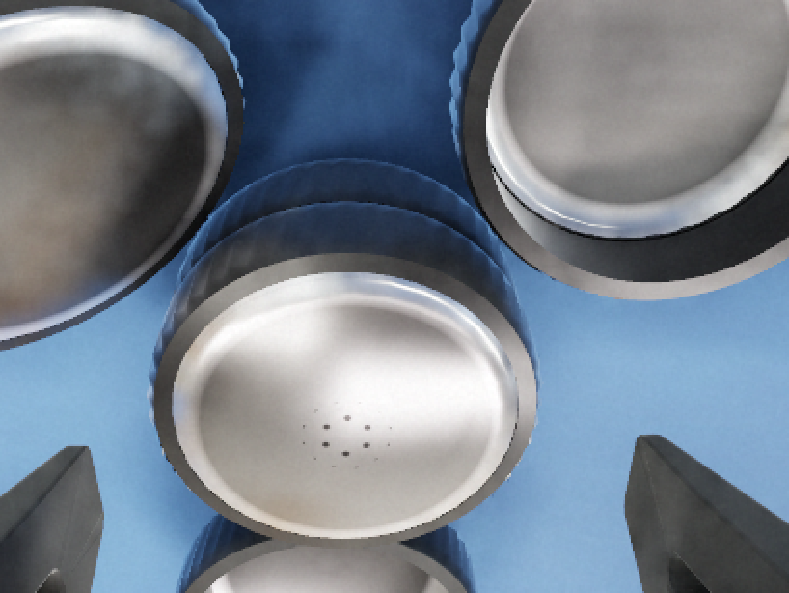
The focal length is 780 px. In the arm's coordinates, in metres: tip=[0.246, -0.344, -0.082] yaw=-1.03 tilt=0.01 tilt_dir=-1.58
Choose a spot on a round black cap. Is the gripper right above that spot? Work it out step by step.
Round black cap: at (406, 402)
Going straight down, the gripper lands at: (365, 448)
Error right in the picture ≈ 0.006 m
Error up in the picture ≈ 0.008 m
Picture right, in the arm's axes = (cos(yaw), sin(yaw)) = (cos(-1.03), sin(-1.03)) = (0.515, -0.857)
Picture up, in the arm's axes = (-sin(yaw), cos(yaw)) = (0.857, 0.515)
Move = error right * picture right + error up * picture up = 0.006 * (0.515, -0.857) + 0.008 * (0.857, 0.515) = (0.010, -0.001) m
New position = tip + move = (0.246, -0.344) + (0.010, -0.001) = (0.256, -0.345) m
Distance to move = sqrt(0.010^2 + (-0.001)^2) = 0.010 m
Lined up (within 0.02 m)? 0.010 < 0.02, so yes
